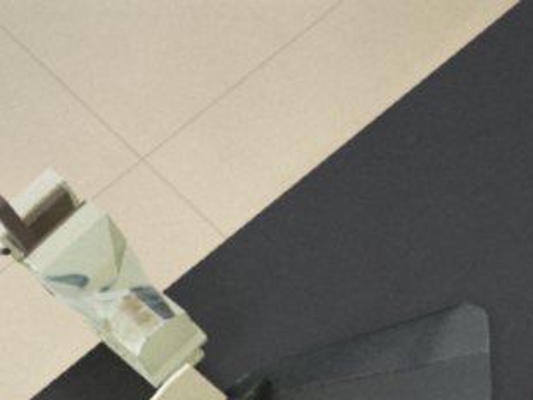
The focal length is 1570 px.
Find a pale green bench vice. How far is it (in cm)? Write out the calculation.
Position in the image: (21, 230)
Opposite edges: (11, 201), (201, 357)
Span in the image = sqrt((201 - 11)^2 + (357 - 201)^2) = 246 px
Real span: about 16.3 cm
Depth = focal length * real span / span in the image = 1570 * 16.3 / 246 = 104.0 cm
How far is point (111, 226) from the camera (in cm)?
102.1
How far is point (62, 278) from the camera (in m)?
1.01
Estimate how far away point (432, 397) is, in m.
1.00
